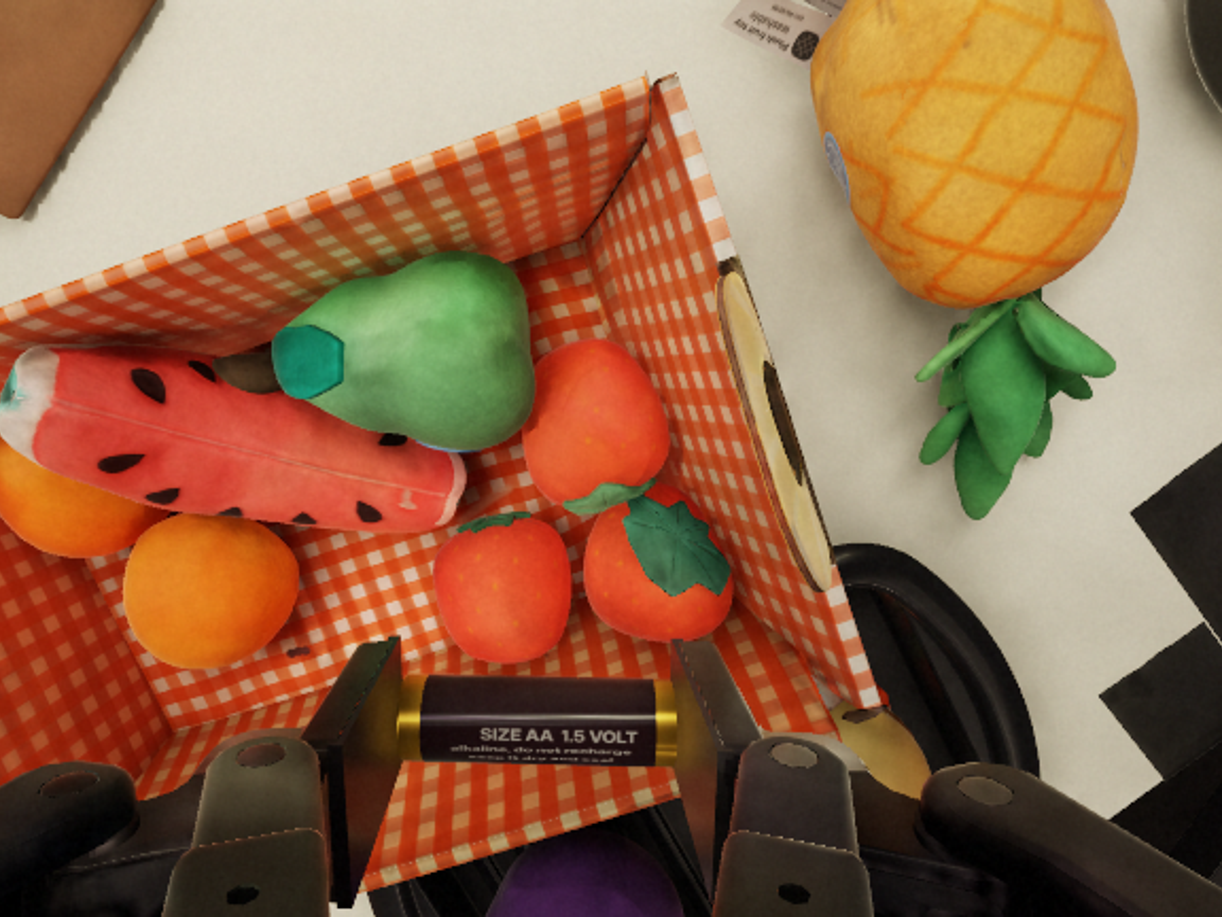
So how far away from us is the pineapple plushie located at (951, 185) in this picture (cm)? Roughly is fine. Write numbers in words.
Twenty-two centimetres
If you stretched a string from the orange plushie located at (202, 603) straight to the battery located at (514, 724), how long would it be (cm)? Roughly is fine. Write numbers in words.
Sixteen centimetres
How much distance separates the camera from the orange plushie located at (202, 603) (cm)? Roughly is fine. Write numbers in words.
Twenty-five centimetres
